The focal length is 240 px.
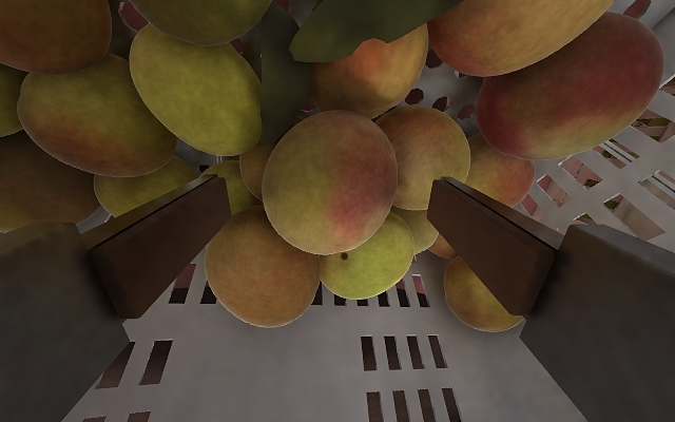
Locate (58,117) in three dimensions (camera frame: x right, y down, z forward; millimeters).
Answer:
(-102, -34, 87)

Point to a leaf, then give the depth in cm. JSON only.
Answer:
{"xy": [282, 64], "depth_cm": 8.7}

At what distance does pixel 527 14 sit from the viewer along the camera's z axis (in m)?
0.067

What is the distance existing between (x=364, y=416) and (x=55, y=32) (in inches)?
8.07

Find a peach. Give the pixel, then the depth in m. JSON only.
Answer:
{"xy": [187, 100], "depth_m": 0.084}

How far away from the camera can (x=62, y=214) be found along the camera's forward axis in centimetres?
12.3

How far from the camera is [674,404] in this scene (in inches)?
1.05

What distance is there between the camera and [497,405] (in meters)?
0.149

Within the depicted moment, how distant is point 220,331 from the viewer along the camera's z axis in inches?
5.37

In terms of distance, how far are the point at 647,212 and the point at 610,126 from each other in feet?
0.189

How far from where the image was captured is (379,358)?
0.496ft

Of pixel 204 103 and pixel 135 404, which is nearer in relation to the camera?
pixel 204 103

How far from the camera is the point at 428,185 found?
4.51 inches

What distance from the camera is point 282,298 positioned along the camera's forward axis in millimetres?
107

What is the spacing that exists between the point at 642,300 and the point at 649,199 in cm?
14.0

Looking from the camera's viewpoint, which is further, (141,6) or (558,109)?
(558,109)

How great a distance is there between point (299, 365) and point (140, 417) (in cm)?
25.6

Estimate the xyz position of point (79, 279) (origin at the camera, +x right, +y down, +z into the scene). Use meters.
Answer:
(-0.040, 0.011, 0.037)

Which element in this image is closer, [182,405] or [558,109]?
[558,109]
